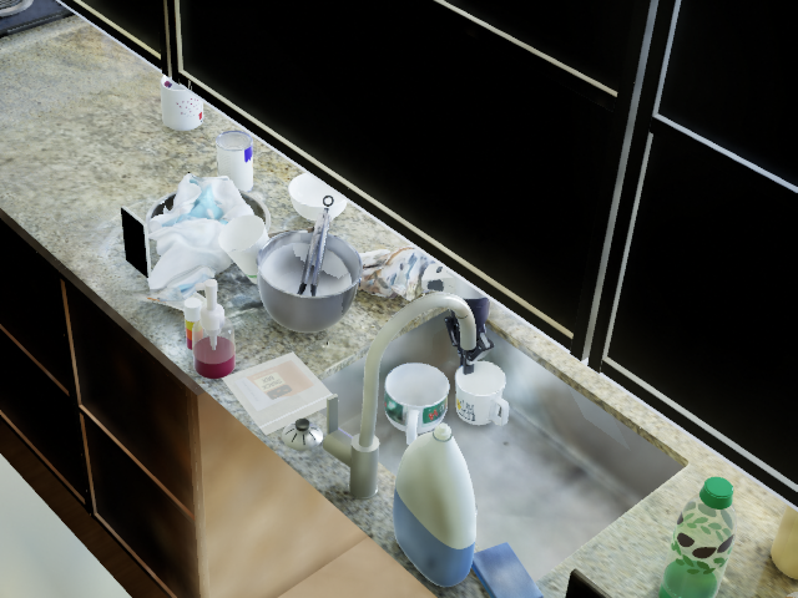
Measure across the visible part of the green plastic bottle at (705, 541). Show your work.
Actual size ~ 8.2 cm
Edges: (673, 532), (731, 548)
Apparent size = sqrt((731 - 673)**2 + (548 - 532)**2) = 60 px
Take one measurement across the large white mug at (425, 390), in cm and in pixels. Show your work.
Actual size ~ 13.2 cm
Edges: (387, 416), (446, 376)
Apparent size = sqrt((446 - 387)**2 + (416 - 376)**2) = 71 px
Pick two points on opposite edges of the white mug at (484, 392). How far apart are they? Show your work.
Actual size ~ 8.5 cm
Edges: (456, 394), (502, 392)
Apparent size = sqrt((502 - 456)**2 + (394 - 392)**2) = 46 px
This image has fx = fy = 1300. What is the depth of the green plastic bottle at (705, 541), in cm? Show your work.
Depth = focal length * actual size / apparent size = 1300 * 8.2 / 60 = 177.7 cm
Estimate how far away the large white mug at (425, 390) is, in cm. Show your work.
Depth = focal length * actual size / apparent size = 1300 * 13.2 / 71 = 241.7 cm
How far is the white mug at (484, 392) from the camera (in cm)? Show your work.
Depth = focal length * actual size / apparent size = 1300 * 8.5 / 46 = 240.2 cm
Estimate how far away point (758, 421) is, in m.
1.30
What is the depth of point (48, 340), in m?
2.75
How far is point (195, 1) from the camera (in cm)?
176.9
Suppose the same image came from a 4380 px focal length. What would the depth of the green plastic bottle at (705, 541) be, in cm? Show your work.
Depth = focal length * actual size / apparent size = 4380 * 8.2 / 60 = 598.6 cm
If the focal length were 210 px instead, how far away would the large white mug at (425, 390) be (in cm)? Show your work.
Depth = focal length * actual size / apparent size = 210 * 13.2 / 71 = 39.0 cm
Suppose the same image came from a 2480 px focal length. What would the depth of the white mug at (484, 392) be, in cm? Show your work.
Depth = focal length * actual size / apparent size = 2480 * 8.5 / 46 = 458.3 cm
